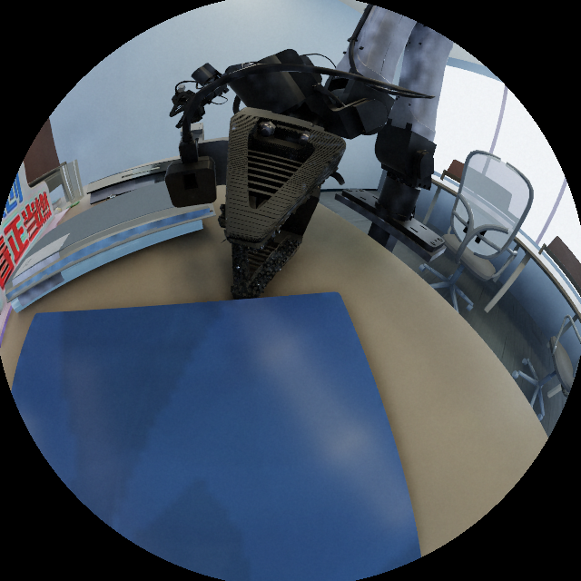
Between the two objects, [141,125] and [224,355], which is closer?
[224,355]

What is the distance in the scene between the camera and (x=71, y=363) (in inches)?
3.15

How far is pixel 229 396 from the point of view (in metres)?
0.097

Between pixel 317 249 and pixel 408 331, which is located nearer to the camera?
pixel 408 331

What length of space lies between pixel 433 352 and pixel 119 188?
2.021 feet

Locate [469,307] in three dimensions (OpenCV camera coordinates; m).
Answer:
(1.511, 0.142, 1.259)

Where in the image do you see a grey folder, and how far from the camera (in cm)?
[103,235], 14.4 cm

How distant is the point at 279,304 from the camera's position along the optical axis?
142 millimetres

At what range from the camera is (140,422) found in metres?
0.075

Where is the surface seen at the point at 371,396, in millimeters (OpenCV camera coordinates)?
(48, 63, 104)

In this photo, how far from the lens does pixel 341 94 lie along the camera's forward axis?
13.9 centimetres

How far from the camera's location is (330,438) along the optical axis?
8.7 centimetres

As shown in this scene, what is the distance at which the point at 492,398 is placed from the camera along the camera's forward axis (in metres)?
0.102

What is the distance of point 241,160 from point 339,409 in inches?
5.45

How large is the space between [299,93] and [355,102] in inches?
2.20

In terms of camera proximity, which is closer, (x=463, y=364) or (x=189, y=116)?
(x=189, y=116)

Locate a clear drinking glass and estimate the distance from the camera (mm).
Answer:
(80, 191), 321 mm

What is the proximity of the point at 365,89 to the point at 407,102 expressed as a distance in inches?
3.70

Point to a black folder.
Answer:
(142, 171)

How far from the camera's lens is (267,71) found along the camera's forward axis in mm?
75
